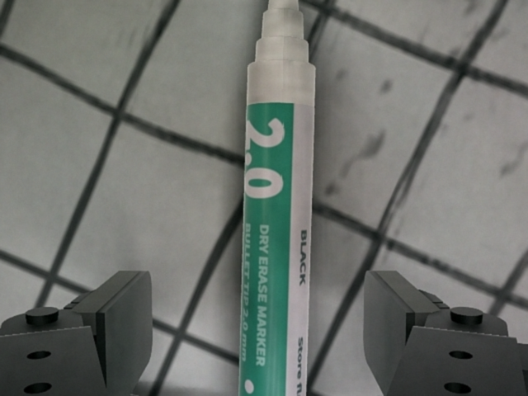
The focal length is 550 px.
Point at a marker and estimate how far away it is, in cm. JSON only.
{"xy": [270, 90], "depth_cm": 12.9}
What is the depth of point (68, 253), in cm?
15.0
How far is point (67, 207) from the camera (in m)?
0.149
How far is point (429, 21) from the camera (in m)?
0.145
